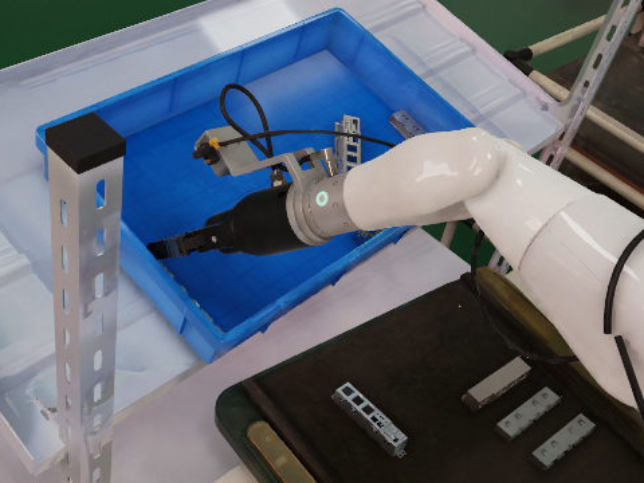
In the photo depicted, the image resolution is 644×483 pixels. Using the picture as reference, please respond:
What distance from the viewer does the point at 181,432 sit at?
1309mm

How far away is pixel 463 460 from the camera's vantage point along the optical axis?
122.1 cm

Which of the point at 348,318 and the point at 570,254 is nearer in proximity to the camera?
the point at 570,254

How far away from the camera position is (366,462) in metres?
1.194

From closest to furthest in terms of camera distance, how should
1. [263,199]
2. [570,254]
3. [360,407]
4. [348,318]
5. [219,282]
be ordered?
[570,254] < [263,199] < [219,282] < [360,407] < [348,318]

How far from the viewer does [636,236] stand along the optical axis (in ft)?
1.946

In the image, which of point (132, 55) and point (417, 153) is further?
point (132, 55)

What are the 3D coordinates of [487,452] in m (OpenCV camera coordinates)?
(0.240, 0.307, 1.238)

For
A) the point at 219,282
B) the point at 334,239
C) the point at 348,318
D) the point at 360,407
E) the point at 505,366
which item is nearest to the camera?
the point at 219,282

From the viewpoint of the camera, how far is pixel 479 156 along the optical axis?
68.6cm

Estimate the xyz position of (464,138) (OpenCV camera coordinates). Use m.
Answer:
(0.117, -0.084, 0.698)

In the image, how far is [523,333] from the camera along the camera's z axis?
141.7 centimetres

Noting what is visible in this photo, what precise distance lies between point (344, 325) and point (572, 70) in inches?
40.71

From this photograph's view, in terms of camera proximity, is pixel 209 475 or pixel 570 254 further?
pixel 209 475

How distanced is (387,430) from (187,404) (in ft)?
1.111

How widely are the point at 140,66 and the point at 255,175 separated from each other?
25.7cm

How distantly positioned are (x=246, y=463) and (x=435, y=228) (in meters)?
1.700

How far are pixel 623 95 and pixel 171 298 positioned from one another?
5.034ft

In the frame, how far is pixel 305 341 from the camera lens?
149.1 cm

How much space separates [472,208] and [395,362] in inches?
27.13

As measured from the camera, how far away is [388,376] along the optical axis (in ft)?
4.325

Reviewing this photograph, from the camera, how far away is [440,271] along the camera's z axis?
1.688 m

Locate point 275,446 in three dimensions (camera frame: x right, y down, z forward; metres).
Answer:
(-0.065, 0.287, 1.181)
